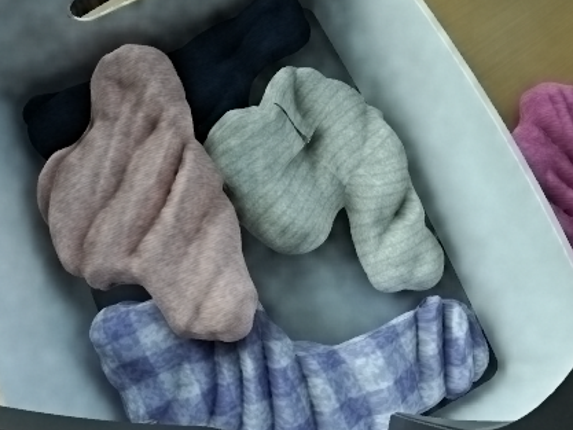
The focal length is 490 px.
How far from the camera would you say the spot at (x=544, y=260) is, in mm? 238 mm
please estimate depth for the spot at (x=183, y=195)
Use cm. 30.1 cm
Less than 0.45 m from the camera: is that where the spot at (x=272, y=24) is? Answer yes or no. yes
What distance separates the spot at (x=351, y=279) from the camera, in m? 0.370 m
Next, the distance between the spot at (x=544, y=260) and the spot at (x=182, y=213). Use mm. 215 mm
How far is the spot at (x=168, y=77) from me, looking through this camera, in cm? 32.7 cm
